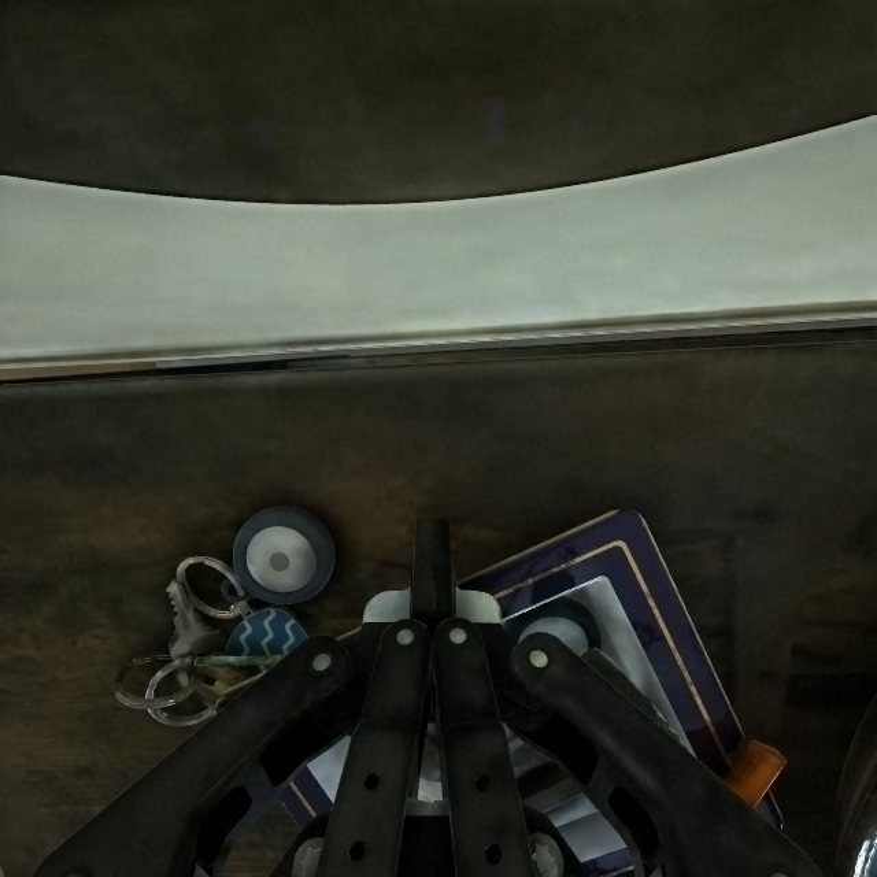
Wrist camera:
the surface at (x=589, y=21) L/R of the fingertips: right
the surface at (x=811, y=425) L/R of the fingertips: right
remaining stroke from the jaw tips to the surface at (x=589, y=21): 15 cm
camera range to the surface at (x=430, y=381): 15 cm
